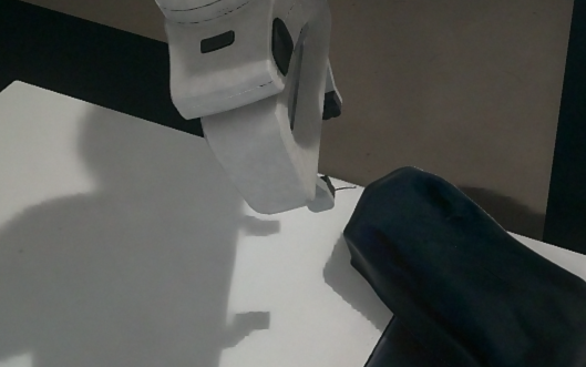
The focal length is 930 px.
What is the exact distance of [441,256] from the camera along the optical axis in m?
0.641

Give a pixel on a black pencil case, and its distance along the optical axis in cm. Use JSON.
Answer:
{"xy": [453, 264], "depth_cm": 63.5}

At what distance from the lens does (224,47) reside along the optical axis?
0.514 metres

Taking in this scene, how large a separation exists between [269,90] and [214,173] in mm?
316

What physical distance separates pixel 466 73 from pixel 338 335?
1.572 m

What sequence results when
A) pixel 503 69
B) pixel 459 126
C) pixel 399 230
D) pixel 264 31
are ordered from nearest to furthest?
1. pixel 264 31
2. pixel 399 230
3. pixel 459 126
4. pixel 503 69

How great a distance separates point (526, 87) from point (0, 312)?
63.18 inches

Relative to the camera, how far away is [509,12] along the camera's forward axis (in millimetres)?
2324

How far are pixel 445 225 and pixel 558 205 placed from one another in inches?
29.34

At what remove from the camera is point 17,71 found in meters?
2.312

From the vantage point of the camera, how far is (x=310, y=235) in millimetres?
745

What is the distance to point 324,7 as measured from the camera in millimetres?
665

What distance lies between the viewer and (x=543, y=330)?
59.9 centimetres

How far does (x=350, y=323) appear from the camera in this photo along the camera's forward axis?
0.675 metres

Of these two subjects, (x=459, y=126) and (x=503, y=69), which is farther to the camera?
(x=503, y=69)

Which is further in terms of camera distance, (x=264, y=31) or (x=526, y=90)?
(x=526, y=90)

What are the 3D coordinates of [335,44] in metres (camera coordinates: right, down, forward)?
(0.104, -0.341, 2.287)

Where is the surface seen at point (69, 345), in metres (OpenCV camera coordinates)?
(-0.165, 0.119, 0.683)
